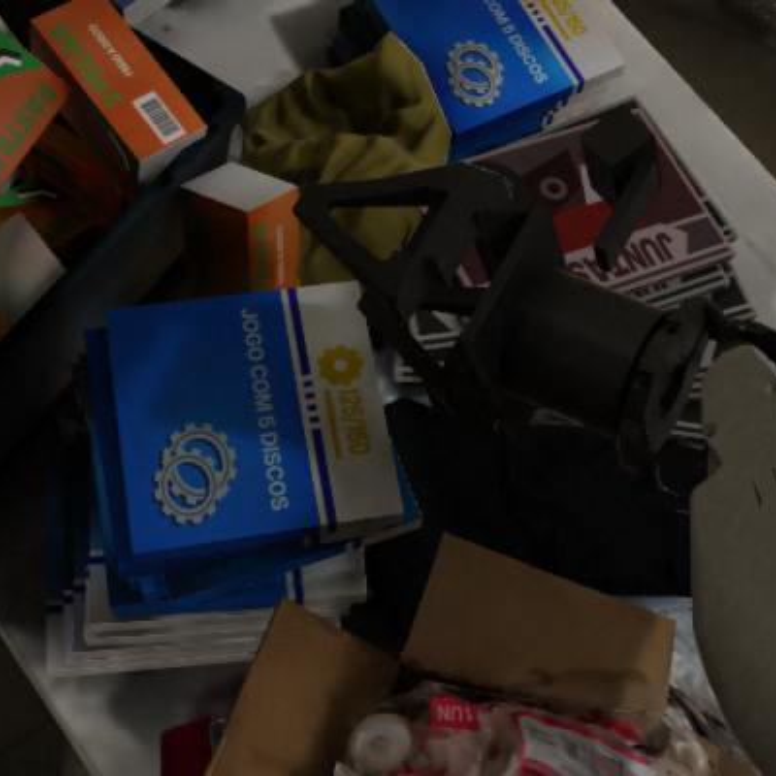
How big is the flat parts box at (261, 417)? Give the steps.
Real span ≈ 12.3 cm
Edges: (118, 436), (381, 403)
Apparent span = sqrt((381 - 118)^2 + (436 - 403)^2) = 265 px
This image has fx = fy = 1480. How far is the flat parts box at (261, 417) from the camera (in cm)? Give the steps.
Depth = focal length * real span / apparent span = 1480 * 12.3 / 265 = 68.7 cm
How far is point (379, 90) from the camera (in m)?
0.914
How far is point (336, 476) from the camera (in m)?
0.693
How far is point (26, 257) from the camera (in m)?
0.792
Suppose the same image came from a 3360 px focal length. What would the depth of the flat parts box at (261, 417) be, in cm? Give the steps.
Depth = focal length * real span / apparent span = 3360 * 12.3 / 265 = 156.0 cm
